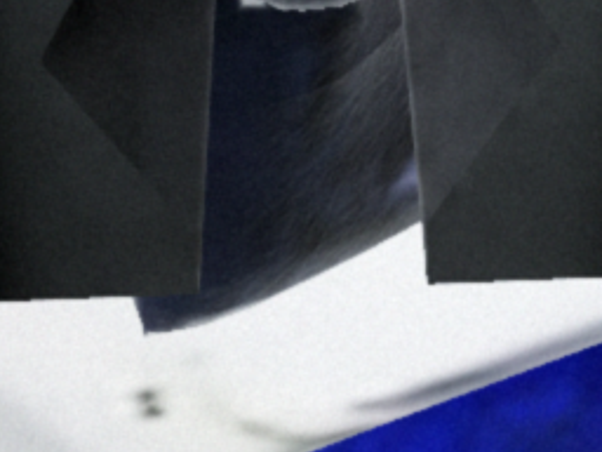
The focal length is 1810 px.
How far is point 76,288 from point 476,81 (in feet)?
0.054

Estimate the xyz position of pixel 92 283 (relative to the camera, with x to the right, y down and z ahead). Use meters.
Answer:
(-0.008, 0.002, 0.067)

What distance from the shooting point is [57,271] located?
66 mm

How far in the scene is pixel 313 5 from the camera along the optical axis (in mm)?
106

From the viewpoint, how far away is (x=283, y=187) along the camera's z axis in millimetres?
131

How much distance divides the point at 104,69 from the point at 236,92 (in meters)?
0.055

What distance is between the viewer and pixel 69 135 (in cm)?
6.3

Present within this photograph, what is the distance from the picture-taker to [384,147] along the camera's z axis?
0.143m

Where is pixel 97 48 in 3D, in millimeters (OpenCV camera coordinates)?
(-7, -6, 65)

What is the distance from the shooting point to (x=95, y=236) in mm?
65

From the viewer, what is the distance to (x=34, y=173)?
0.064 metres

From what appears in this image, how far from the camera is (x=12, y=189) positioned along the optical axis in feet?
0.210

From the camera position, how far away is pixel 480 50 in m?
0.067

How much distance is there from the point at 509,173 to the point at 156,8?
0.017 metres

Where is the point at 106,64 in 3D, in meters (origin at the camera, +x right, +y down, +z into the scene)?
(-0.007, -0.006, 0.065)
